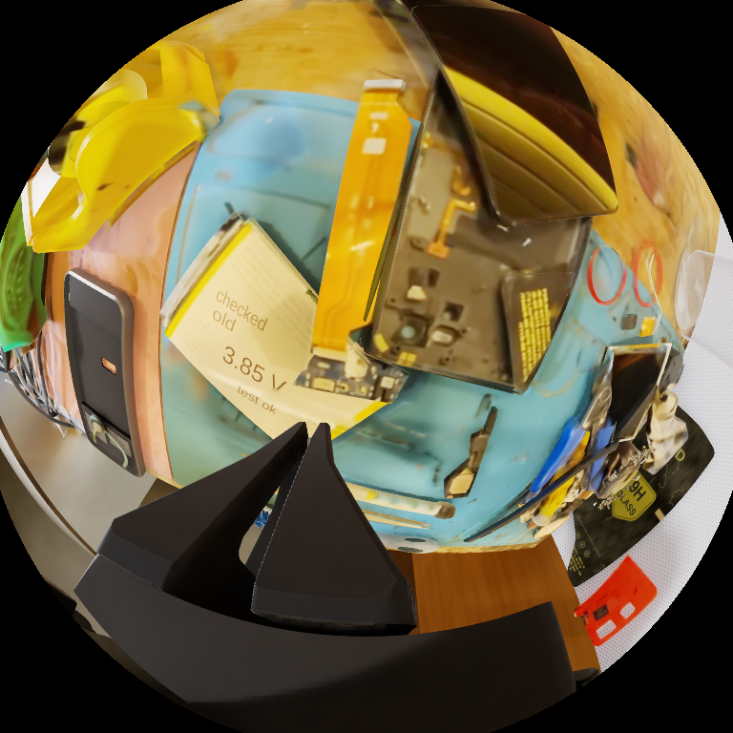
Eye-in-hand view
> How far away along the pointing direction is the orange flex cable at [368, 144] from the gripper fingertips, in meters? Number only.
0.017
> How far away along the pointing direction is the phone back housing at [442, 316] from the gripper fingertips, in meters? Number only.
0.015
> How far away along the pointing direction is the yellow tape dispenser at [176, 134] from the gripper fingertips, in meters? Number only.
0.007
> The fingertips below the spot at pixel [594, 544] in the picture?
No.
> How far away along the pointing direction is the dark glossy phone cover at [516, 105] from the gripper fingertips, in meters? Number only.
0.010
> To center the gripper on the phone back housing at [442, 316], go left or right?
right
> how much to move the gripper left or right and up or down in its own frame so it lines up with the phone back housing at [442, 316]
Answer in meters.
right 0.048, up 0.043
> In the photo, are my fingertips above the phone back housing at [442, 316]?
No.
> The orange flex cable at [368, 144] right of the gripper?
Yes.
